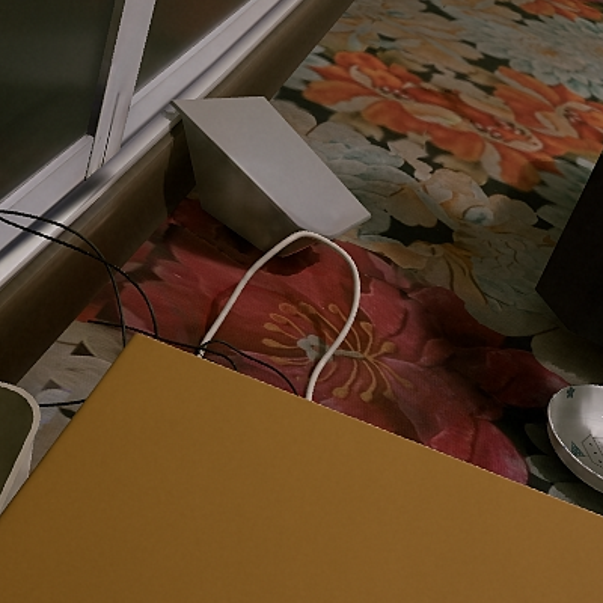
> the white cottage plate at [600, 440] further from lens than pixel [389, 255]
No.
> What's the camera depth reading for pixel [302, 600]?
About 0.47 meters.
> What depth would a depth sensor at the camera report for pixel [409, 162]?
About 1.73 meters.
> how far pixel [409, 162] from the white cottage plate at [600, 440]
About 0.65 meters.
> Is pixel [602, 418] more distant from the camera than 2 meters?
No.
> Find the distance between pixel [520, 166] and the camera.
About 1.84 meters.
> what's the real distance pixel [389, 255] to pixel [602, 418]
About 0.37 meters.
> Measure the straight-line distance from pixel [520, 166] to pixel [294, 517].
About 1.42 meters.
